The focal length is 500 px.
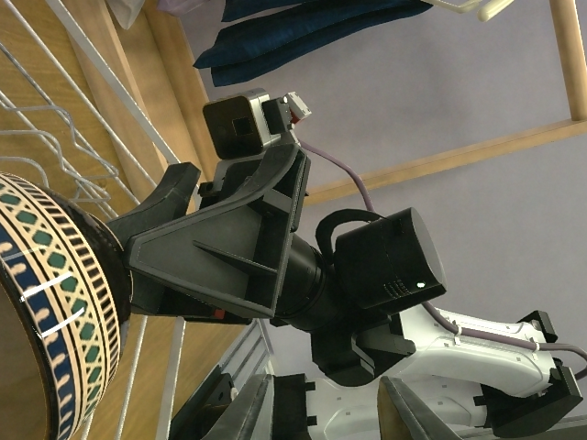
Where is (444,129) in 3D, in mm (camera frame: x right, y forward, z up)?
(244, 791, 146)

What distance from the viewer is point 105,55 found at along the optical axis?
0.587 meters

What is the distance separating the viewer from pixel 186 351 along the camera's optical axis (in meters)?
0.660

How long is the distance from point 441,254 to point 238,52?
47.1 centimetres

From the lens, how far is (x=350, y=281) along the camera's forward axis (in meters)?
0.333

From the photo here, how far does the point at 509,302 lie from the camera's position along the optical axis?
2.699 ft

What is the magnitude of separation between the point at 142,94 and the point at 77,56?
12.6cm

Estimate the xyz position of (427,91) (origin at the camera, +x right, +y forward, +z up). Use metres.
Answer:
(0.215, 0.785, 0.207)

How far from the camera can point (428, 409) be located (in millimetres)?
99

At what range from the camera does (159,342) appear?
23.90 inches

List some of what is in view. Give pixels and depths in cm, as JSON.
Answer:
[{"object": "cream hanger", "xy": [488, 7], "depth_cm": 40.1}]

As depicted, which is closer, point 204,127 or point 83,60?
point 83,60

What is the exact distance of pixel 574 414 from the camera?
837mm

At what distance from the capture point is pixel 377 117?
2.658ft

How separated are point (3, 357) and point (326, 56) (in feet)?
2.279

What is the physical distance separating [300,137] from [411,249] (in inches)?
21.88

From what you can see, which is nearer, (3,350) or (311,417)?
(3,350)

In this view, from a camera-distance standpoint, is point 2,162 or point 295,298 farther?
point 2,162
